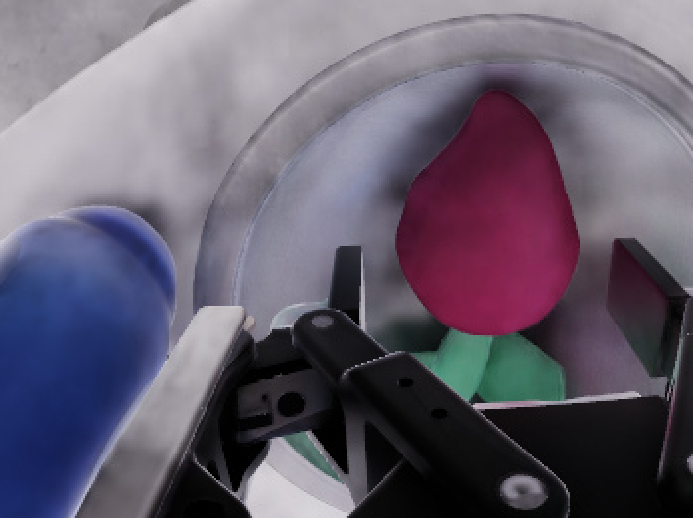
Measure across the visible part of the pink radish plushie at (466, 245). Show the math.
True size ≈ 5.4 cm
Opposite edges: (395, 245), (579, 245)
Apparent size = 579 - 395 = 184 px
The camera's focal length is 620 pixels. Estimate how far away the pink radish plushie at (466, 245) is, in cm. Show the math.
Depth = focal length · true size / apparent size = 620 · 5.4 / 184 = 18.2 cm
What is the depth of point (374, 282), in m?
0.22
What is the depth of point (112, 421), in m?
0.10
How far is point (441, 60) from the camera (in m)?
0.14
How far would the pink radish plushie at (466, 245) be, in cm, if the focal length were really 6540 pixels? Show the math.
Depth = focal length · true size / apparent size = 6540 · 5.4 / 184 = 191.9 cm
